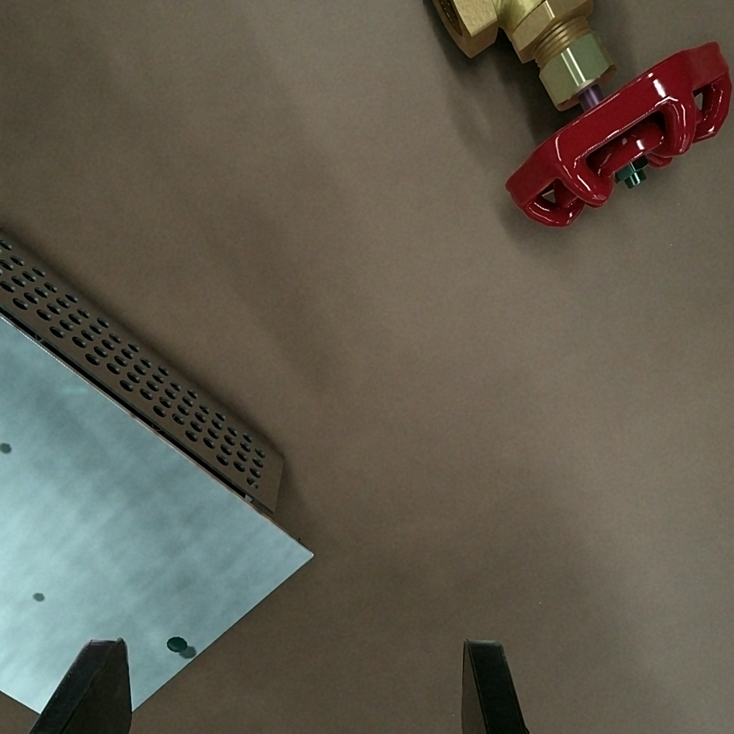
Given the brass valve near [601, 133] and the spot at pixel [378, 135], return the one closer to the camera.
The nearer one is the brass valve near [601, 133].

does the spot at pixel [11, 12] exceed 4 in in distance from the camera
Yes

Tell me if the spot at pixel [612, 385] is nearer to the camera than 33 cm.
Yes

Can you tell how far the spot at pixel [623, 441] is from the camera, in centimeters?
21.1 cm from the camera.

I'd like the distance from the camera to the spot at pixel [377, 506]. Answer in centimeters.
Looks like 21.8 cm.

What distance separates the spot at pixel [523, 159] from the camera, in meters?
0.179 m, roughly.

